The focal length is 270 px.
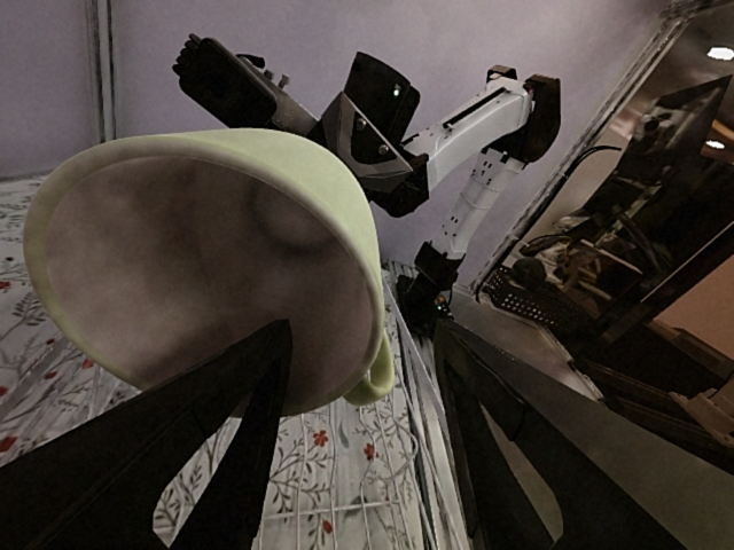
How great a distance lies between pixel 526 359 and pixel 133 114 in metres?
1.078

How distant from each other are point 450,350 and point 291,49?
71.7 centimetres

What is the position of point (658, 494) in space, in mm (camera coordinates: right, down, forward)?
(30, 23, 28)

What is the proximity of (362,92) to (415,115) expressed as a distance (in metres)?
0.458

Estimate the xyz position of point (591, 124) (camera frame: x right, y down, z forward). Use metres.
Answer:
(0.517, -0.348, 0.627)

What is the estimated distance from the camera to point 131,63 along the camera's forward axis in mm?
576

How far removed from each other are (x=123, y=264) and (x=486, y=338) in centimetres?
68.8

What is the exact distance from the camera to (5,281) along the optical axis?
31.5 centimetres

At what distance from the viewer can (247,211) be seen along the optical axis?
0.146m

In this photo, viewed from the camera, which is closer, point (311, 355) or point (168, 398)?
point (168, 398)

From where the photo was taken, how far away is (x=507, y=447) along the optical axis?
1.333 ft

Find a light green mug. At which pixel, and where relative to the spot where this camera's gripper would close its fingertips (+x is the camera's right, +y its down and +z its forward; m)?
[244,203], offset (-0.063, -0.059, 0.048)

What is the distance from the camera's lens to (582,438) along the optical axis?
0.036 metres

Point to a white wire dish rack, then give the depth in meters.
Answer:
(397,493), 0.275 meters

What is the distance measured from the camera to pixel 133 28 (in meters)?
0.547

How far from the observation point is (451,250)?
50.7 cm

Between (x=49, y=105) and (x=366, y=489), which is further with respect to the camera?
(x=49, y=105)

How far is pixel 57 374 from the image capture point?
264mm

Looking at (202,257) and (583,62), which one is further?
(583,62)
